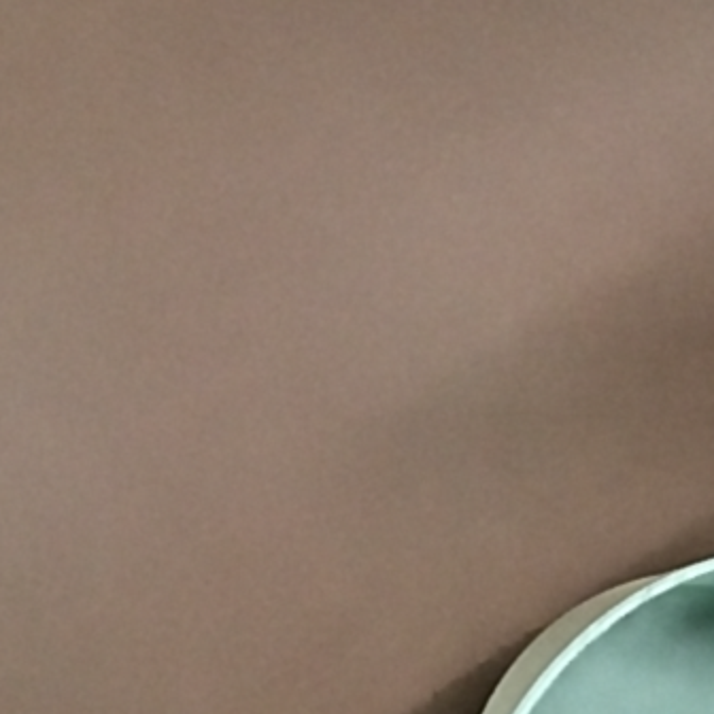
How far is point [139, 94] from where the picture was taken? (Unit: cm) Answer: 18.8 centimetres.
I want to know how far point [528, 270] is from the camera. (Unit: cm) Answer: 18.9 centimetres.
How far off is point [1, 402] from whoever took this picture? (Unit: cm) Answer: 17.8 centimetres.
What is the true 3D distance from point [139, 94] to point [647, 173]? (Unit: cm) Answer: 11.8 centimetres.
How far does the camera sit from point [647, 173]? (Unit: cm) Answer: 19.3 centimetres.
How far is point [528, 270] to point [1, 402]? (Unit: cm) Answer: 11.7 centimetres.
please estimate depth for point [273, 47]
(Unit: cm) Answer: 19.1 centimetres.
